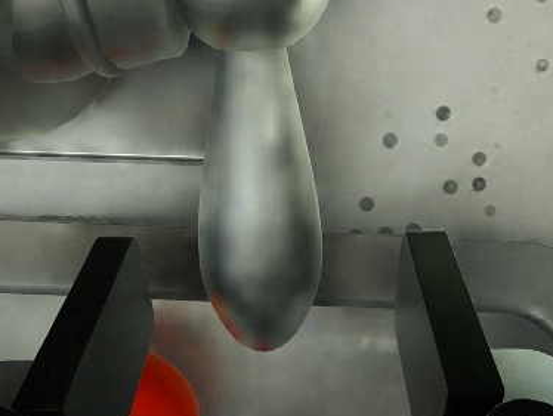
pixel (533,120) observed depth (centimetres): 12.3
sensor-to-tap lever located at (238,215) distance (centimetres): 8.9
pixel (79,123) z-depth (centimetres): 11.0
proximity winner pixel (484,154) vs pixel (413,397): pixel (413,397)
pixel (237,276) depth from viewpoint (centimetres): 9.2
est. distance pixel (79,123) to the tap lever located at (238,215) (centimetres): 4.1
